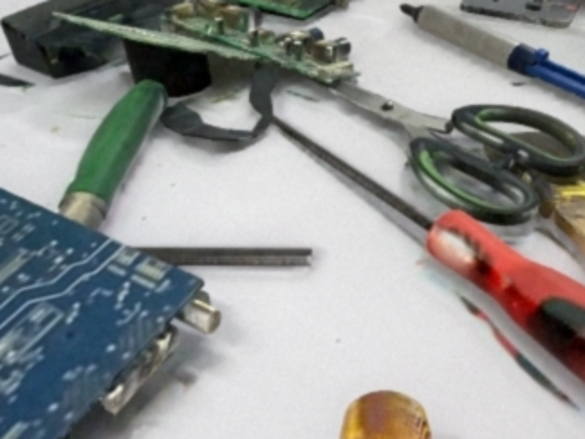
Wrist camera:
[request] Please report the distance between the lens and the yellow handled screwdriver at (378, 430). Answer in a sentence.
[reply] The image puts the yellow handled screwdriver at (378, 430) at a depth of 0.116 m.
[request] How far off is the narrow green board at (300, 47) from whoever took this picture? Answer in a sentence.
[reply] From where the picture was taken, the narrow green board at (300, 47) is about 0.341 m away.
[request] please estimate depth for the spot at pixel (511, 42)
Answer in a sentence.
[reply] Relative to the camera, the spot at pixel (511, 42) sits at a depth of 0.351 m.
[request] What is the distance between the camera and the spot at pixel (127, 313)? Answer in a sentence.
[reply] The estimated depth of the spot at pixel (127, 313) from the camera is 0.177 m.
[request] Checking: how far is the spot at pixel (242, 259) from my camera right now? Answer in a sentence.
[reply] From where the picture was taken, the spot at pixel (242, 259) is about 0.225 m away.
